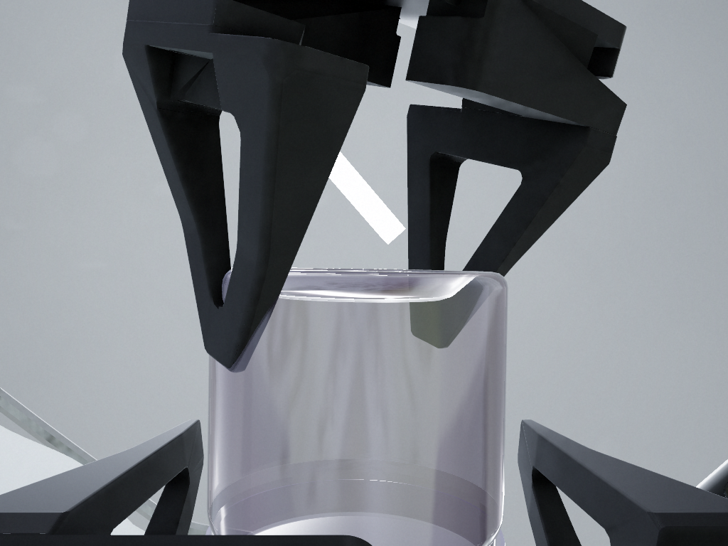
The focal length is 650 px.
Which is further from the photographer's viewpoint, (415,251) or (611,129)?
(415,251)

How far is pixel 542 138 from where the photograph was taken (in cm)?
18.1

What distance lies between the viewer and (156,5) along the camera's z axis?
0.450 feet

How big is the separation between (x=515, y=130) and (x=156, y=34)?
0.102 meters

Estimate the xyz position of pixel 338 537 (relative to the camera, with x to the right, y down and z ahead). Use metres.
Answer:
(-0.004, 0.041, 0.101)

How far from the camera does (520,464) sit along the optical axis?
0.595 feet

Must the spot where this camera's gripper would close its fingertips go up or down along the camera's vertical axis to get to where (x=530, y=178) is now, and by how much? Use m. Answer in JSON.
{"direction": "up", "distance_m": 0.074}

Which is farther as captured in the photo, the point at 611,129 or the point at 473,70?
the point at 611,129

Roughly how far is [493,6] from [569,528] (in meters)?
0.123

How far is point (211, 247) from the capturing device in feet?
0.504

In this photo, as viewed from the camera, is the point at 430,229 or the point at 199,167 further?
the point at 430,229

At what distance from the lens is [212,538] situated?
0.330ft

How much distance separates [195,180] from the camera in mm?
152

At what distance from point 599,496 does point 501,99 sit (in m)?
0.087

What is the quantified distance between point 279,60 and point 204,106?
0.052 metres

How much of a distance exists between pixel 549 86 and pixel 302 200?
7.2 centimetres

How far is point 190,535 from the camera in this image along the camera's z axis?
0.331 ft

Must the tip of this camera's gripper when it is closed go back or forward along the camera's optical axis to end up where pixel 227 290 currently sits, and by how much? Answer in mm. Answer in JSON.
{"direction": "back", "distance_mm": 37}

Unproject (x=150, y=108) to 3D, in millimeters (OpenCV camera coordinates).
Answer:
(-49, -38, 149)

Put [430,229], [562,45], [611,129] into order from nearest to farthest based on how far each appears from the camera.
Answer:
[562,45] → [611,129] → [430,229]

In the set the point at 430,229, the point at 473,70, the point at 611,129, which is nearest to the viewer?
the point at 473,70

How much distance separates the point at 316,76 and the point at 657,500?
0.308 feet

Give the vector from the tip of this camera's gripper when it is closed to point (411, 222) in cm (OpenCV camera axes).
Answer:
(1.7, -6.4, 3.1)

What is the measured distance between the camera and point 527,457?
173mm

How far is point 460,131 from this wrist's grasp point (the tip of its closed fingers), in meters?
0.098

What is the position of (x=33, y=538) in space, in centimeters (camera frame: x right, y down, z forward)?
(-5.2, 4.1, 10.1)

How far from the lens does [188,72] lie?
0.142 m
